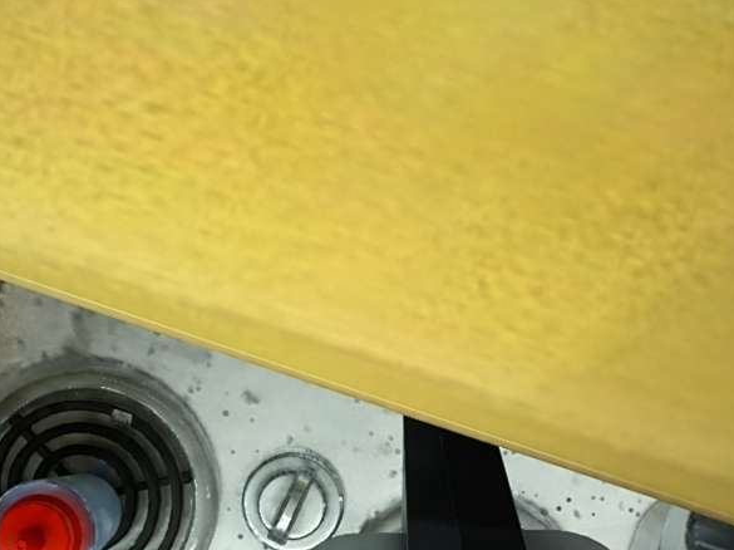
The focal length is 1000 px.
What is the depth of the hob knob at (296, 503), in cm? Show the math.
Real span ≈ 3.5 cm
Edges: (259, 517), (324, 493)
Span in pixels = √((324 - 259)² + (517 - 493)²) = 69 px
Distance from the camera = focal length × real span / span in pixels = 1000 × 3.5 / 69 = 50.7 cm
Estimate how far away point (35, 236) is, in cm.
10.0
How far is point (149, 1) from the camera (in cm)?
9.9
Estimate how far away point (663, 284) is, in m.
0.099
